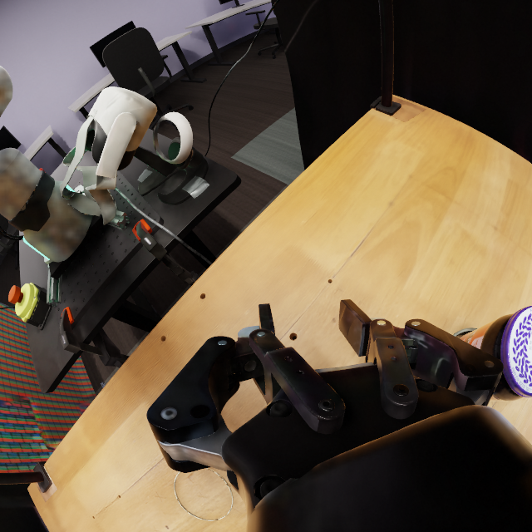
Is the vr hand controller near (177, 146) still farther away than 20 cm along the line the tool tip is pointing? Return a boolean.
true
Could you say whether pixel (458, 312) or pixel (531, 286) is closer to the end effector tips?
pixel (458, 312)
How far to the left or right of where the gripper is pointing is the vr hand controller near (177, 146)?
left by 16.3 cm
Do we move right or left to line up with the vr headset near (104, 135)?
left
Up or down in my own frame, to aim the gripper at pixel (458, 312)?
down
